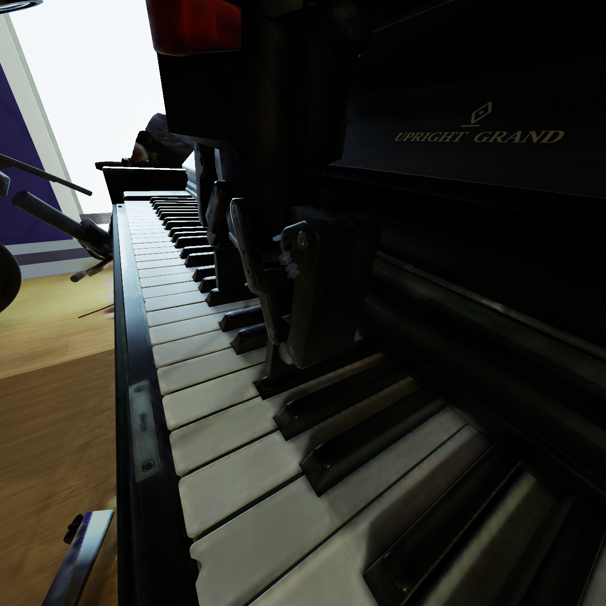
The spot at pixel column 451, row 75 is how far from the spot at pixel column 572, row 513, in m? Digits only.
0.287

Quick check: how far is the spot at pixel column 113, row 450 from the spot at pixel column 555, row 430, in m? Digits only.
1.111

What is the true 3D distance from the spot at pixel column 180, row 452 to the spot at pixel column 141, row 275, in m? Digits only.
0.210

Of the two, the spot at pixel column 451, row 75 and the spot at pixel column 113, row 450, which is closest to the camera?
spot at pixel column 451, row 75

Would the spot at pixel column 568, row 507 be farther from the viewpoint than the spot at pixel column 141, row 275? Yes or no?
no

